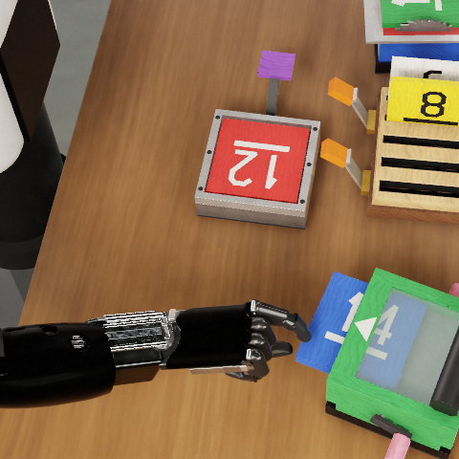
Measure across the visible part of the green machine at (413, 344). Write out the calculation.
Physical size ≈ 17.1 cm
Edges: (381, 436), (434, 288)
Size in the image = √((434 − 381)² + (436 − 288)²) = 157 px
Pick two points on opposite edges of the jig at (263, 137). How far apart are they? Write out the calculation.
Physical size ≈ 14.0 cm
Edges: (211, 128), (319, 147)
Size in the image = √((319 − 211)² + (147 − 128)²) = 110 px
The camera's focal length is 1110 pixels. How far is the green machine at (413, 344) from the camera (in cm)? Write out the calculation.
Depth = focal length × physical size / size in the image = 1110 × 17.1 / 157 = 120.9 cm
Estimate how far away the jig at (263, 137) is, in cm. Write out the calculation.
Depth = focal length × physical size / size in the image = 1110 × 14.0 / 110 = 141.3 cm
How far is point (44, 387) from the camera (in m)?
1.083
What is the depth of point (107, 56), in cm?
153.9
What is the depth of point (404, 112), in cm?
141.4
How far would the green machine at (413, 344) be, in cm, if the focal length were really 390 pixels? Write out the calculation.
Depth = focal length × physical size / size in the image = 390 × 17.1 / 157 = 42.5 cm
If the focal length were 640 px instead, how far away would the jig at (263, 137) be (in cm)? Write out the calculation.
Depth = focal length × physical size / size in the image = 640 × 14.0 / 110 = 81.5 cm
